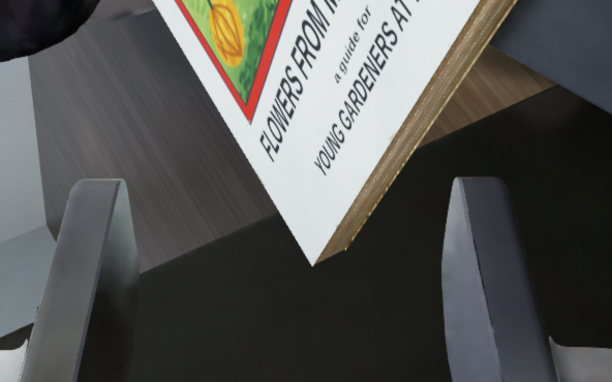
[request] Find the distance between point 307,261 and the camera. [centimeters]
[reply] Point 307,261 sits about 44.6 cm away.
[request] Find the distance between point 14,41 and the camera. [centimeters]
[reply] Point 14,41 sits about 68.0 cm away.
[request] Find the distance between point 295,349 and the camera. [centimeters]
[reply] Point 295,349 sits about 42.2 cm away.
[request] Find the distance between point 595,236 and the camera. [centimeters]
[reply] Point 595,236 sits about 48.7 cm away.
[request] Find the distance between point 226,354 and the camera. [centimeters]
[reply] Point 226,354 sits about 41.4 cm away.
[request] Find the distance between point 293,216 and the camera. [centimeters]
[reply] Point 293,216 sits about 20.4 cm away.
